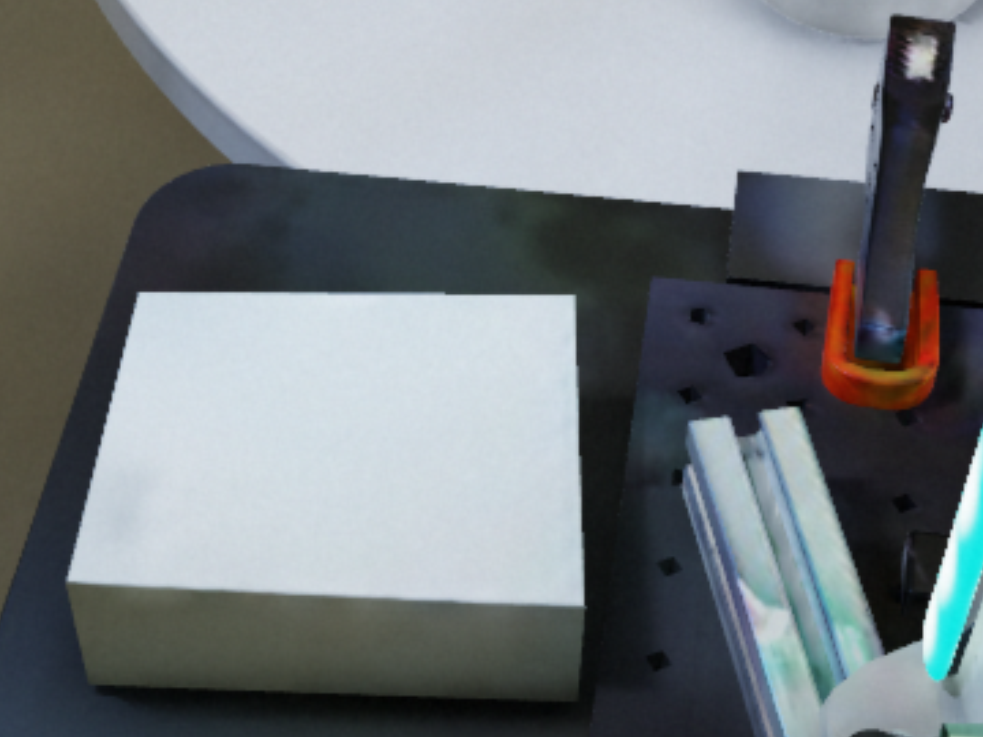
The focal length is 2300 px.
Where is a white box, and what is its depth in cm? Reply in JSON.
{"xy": [435, 566], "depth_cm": 48.6}
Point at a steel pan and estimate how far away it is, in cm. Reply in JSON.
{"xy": [806, 6], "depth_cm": 81.1}
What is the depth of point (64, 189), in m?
1.849
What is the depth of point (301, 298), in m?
0.537
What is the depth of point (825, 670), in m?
0.476
